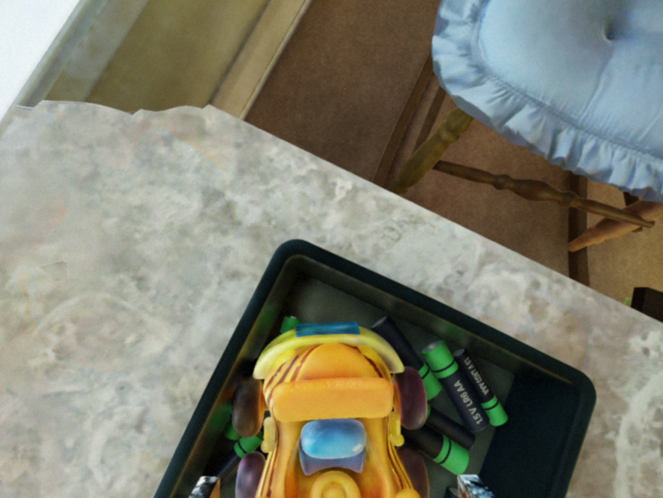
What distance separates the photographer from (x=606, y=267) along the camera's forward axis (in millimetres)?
830

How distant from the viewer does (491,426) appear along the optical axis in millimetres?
217

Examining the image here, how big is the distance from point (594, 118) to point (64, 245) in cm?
47.6

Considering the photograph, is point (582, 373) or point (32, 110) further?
point (32, 110)

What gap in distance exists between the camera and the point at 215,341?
223 millimetres

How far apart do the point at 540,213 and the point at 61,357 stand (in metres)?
0.907

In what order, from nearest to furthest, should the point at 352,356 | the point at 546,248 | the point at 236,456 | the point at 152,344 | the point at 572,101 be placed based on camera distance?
the point at 352,356 < the point at 236,456 < the point at 152,344 < the point at 572,101 < the point at 546,248

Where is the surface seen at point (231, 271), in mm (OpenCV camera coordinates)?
(-64, 14, 228)

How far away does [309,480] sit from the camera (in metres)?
0.171

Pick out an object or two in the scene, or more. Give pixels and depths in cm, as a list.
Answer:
- battery (488, 407): 20.9 cm
- orange car (337, 402): 14.4 cm
- rocking chair (579, 265): 75.7 cm

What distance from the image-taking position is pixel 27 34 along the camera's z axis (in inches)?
11.10

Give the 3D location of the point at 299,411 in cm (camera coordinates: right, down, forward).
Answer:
(-1.3, 6.4, 14.4)

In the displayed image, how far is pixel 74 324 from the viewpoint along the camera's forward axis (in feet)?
0.723

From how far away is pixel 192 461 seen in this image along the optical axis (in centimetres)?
17.7

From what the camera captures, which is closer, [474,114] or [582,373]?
[582,373]

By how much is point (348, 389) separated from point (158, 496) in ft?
0.343

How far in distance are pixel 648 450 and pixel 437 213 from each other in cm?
63.8

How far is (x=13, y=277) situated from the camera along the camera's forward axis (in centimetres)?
22.2
